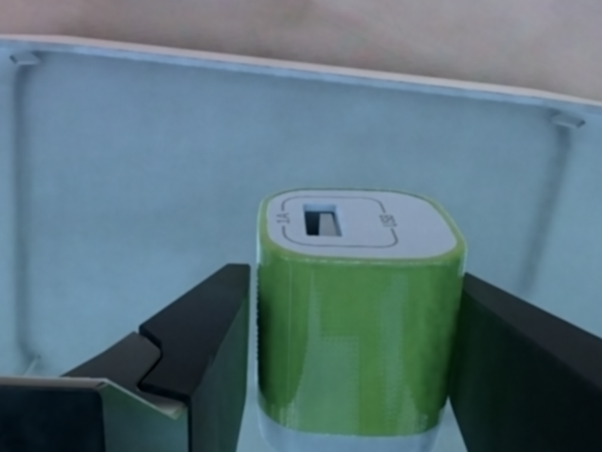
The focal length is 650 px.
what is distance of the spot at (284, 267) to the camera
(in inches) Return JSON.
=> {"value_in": 3.5}
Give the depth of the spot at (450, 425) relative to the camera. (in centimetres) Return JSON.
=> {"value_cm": 24.2}
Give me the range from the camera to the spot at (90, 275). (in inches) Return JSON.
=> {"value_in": 8.6}
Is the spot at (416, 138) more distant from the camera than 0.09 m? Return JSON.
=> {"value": true}
